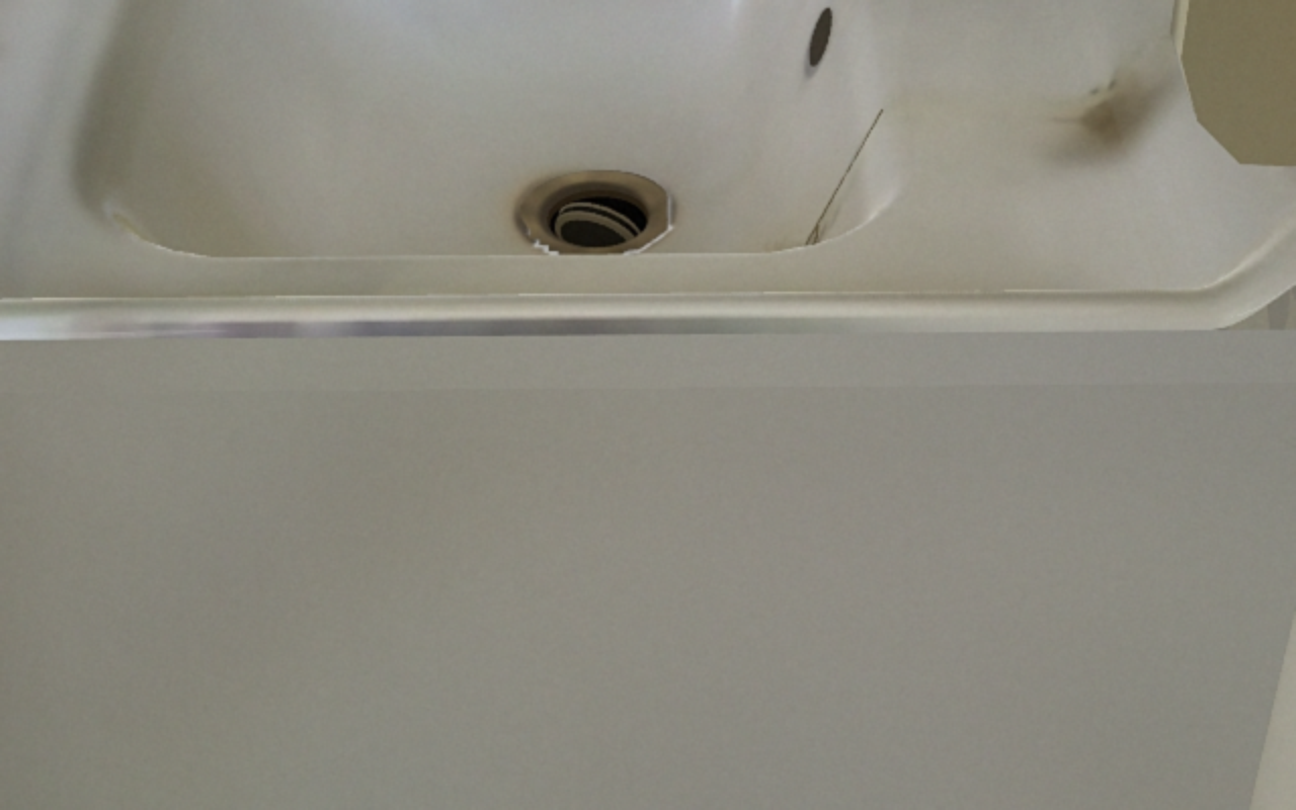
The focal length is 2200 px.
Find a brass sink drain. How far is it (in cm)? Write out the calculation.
Position in the image: (649, 193)
Edge pixels: (520, 212), (667, 212)
Span in pixels = 667 - 520 = 147 px
Physical span ≈ 6.4 cm
Depth = focal length · physical span / span in pixels = 2200 · 6.4 / 147 = 95.8 cm
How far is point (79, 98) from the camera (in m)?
0.790
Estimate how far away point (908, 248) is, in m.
0.712
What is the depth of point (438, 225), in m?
0.937
